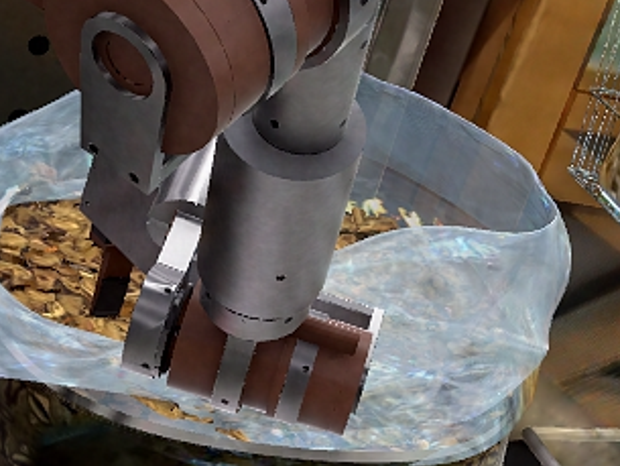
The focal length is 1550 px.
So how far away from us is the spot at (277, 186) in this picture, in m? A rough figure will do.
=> 0.7
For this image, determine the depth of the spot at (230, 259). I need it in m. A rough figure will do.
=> 0.8
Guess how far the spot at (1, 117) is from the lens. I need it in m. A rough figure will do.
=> 1.7
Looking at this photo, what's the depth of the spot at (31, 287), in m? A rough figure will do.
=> 1.4
